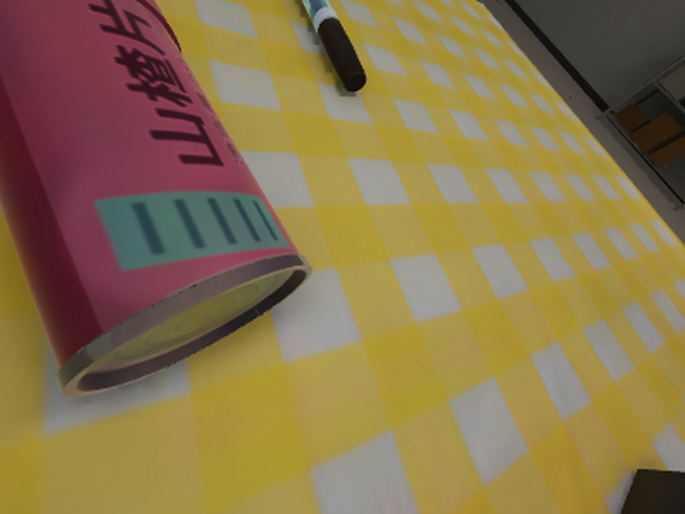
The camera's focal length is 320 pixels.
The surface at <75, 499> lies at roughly 2.6 inches from the camera.
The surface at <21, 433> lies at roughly 2.6 inches from the camera.
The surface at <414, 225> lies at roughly 6.1 inches from the camera.
